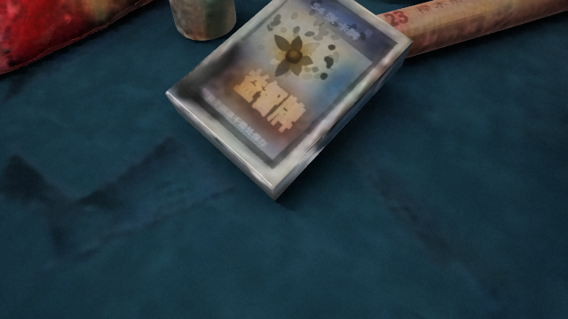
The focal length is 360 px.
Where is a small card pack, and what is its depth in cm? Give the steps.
Location: (273, 73)
Edges: (241, 26), (346, 123)
Size in the image = sqrt((346 - 241)^2 + (123 - 26)^2) = 143 px
Actual size: about 6.2 cm
Distance from the camera = focal length * actual size / size in the image = 360 * 6.2 / 143 = 15.6 cm
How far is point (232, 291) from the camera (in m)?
0.129
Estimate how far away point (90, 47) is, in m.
0.225
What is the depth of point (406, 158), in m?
0.165
